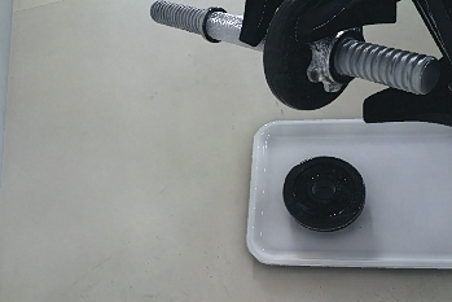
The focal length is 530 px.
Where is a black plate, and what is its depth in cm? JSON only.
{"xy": [319, 211], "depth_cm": 59.6}
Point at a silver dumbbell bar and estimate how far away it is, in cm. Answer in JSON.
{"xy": [368, 61], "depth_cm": 35.4}
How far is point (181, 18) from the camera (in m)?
0.53
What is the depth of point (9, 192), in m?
0.71
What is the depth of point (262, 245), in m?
0.61
